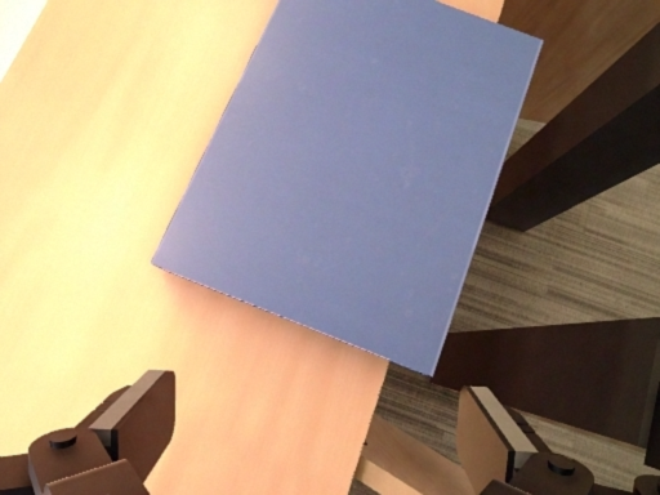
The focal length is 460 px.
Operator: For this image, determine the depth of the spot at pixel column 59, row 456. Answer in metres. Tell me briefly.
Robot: 0.089 metres from the camera.
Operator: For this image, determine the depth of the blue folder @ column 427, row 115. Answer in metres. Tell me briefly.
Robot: 0.396 metres from the camera.
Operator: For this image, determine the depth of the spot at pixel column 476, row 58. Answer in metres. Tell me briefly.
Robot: 0.410 metres from the camera.
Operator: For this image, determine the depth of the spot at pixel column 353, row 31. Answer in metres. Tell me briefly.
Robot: 0.411 metres from the camera.
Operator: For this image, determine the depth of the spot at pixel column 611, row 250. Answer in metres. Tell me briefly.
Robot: 1.365 metres from the camera.
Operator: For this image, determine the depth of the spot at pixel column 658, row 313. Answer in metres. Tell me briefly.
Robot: 1.334 metres from the camera.
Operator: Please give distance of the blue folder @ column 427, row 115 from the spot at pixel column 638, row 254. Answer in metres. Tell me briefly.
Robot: 1.284 metres
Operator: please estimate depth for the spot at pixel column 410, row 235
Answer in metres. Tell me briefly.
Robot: The spot at pixel column 410, row 235 sits about 0.374 metres away.
